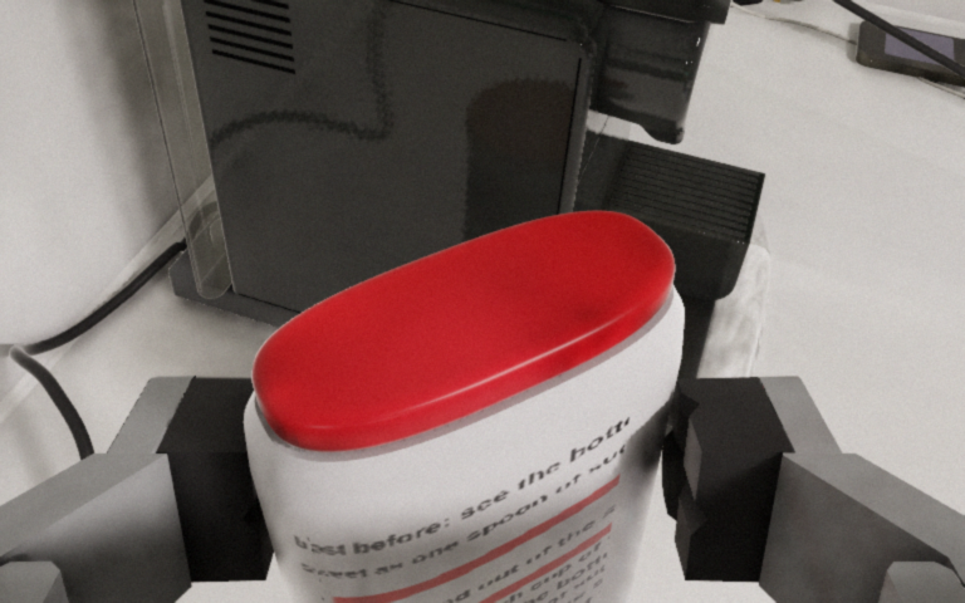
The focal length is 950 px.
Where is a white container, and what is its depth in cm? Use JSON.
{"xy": [483, 353], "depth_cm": 8.9}
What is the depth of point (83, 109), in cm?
51.6
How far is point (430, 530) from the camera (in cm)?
9.5
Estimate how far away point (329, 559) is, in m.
0.10
